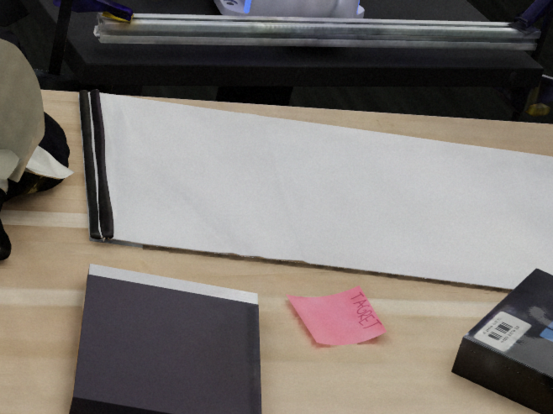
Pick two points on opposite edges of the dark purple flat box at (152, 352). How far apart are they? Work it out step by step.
True size: about 15.0 cm
Endpoints: (78, 340), (260, 371)
Size in pixels = sqrt((260 - 78)^2 + (371 - 340)^2) = 185 px
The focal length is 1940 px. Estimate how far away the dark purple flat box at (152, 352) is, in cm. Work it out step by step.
Depth = focal length * true size / size in pixels = 1940 * 15.0 / 185 = 157.3 cm
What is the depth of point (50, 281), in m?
1.671
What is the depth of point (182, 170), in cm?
189.1
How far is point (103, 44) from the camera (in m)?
2.110
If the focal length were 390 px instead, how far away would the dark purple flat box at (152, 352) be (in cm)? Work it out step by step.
Depth = focal length * true size / size in pixels = 390 * 15.0 / 185 = 31.6 cm
